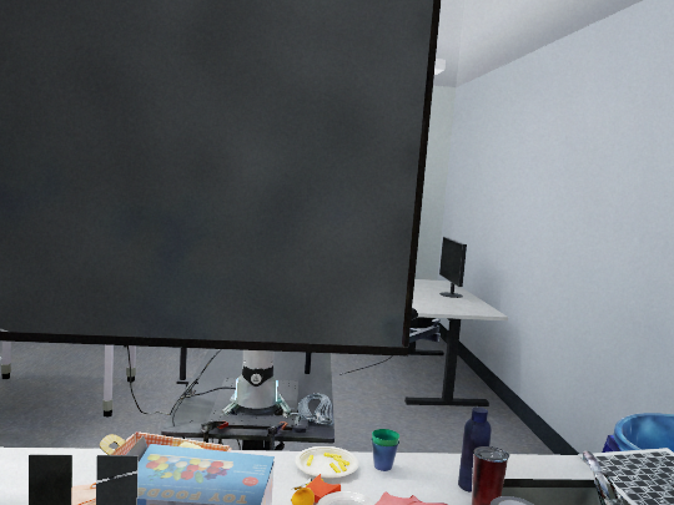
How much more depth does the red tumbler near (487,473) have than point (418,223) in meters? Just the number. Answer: 0.4
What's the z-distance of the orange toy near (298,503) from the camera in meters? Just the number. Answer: 1.4
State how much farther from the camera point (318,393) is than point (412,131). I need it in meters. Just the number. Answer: 1.4
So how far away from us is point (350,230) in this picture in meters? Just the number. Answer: 1.1
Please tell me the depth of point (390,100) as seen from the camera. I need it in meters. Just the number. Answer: 1.0
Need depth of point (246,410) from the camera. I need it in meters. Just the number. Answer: 2.2
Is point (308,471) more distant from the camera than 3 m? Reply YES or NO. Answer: NO
